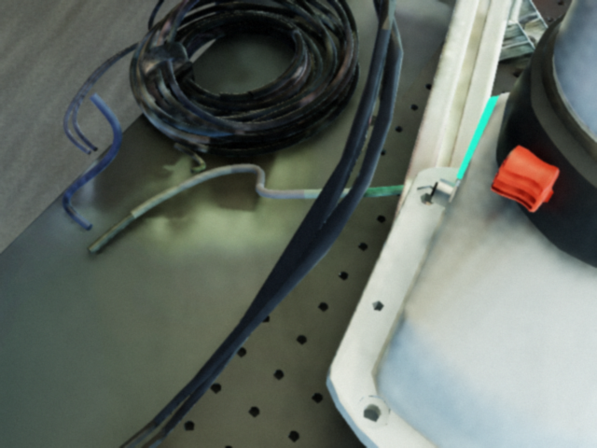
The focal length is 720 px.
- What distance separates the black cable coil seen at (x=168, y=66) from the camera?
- It's about 49.5 centimeters away.
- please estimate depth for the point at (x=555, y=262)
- About 28.0 centimeters from the camera.
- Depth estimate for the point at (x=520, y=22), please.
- Approximately 54.4 centimeters.
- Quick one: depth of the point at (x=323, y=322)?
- Maybe 42.7 centimeters.
